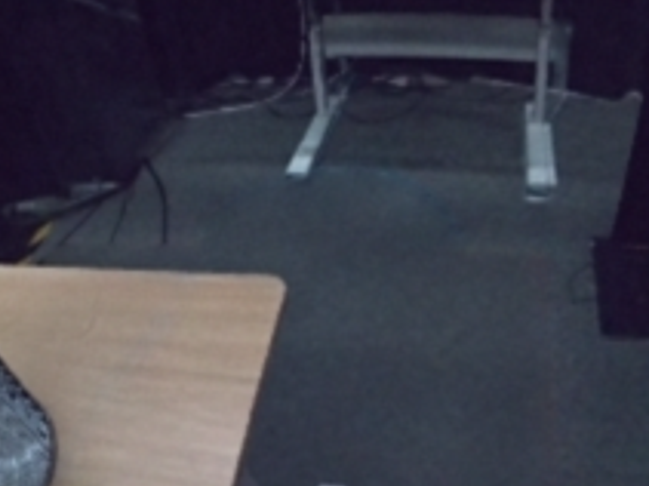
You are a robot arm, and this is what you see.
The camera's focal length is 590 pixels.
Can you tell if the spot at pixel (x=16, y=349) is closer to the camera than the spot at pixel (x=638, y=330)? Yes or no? Yes
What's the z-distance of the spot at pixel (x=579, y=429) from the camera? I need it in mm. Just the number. 1066
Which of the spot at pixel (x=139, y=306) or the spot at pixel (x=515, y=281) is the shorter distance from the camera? spot at pixel (x=139, y=306)
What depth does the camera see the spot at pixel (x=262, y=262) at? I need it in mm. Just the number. 1571
